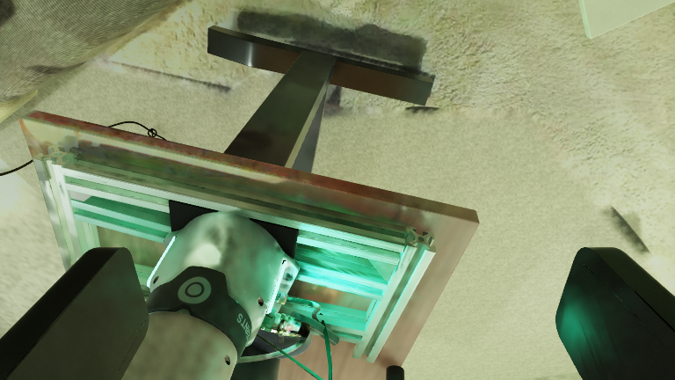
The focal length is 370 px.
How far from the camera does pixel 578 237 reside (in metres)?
1.344

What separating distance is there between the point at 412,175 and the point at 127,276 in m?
1.255

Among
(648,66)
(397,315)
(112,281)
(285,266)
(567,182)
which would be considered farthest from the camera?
(567,182)

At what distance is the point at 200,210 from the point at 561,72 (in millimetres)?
1040

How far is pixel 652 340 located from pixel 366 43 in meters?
1.097

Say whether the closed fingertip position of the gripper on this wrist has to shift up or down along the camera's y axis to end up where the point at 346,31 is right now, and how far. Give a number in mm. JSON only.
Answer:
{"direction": "up", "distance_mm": 462}

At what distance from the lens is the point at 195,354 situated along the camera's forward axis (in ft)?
1.108

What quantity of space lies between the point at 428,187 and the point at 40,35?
3.654 ft

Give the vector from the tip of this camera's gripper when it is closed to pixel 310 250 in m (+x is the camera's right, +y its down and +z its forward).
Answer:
(-0.041, 0.071, 0.436)

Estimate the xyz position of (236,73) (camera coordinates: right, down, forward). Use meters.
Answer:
(-0.314, -0.364, 1.159)

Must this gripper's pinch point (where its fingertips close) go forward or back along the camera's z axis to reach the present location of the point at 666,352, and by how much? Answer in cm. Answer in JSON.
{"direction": "back", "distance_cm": 3.6}

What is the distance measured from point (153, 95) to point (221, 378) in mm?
1136

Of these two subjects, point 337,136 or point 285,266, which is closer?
point 285,266

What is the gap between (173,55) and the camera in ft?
3.783

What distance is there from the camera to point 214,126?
1.277 m

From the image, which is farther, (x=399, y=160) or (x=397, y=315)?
(x=399, y=160)

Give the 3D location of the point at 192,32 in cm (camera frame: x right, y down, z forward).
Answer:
(-43.0, -46.9, 110.3)

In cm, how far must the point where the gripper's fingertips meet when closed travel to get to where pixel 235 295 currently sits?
35.1

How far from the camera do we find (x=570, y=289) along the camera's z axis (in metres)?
0.073

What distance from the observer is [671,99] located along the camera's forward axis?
1039 millimetres

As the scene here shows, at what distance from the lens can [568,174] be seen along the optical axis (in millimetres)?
1209

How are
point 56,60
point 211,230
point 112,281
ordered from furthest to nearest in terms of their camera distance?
point 56,60 > point 211,230 > point 112,281

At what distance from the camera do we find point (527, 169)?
1.217m

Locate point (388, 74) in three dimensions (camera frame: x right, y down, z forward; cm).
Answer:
(13.4, -30.7, 98.6)

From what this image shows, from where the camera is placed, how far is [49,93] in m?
1.289

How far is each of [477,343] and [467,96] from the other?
1239mm
